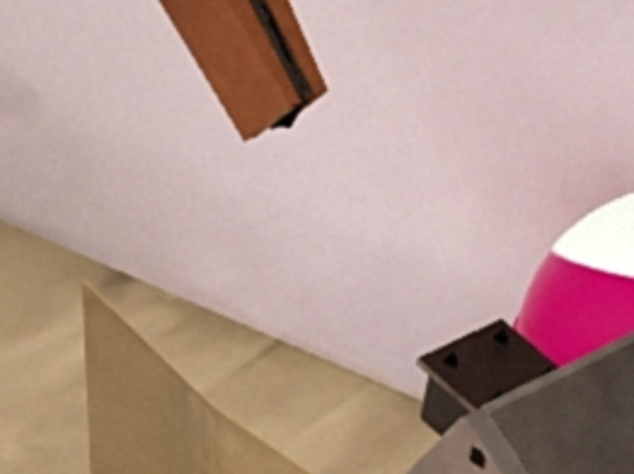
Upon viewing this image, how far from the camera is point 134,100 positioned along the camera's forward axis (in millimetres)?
2708

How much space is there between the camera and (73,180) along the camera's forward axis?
2.79 meters

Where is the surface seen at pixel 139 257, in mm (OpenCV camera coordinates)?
(-143, 16, 2787)

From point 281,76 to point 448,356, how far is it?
122 mm

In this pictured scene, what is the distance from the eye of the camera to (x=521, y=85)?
2.45 metres

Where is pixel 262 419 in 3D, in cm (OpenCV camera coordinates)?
(-4.1, 13.9, 263.3)

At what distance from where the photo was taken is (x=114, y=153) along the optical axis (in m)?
2.75

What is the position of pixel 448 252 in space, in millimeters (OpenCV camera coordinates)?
(97, 12, 2566)

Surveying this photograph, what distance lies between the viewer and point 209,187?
8.853 feet

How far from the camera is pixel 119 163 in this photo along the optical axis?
2.75m

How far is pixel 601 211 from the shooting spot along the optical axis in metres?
2.29

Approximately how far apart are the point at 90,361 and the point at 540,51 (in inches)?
58.10

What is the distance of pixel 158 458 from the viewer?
952 millimetres

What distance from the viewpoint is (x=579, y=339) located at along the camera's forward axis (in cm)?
222.4
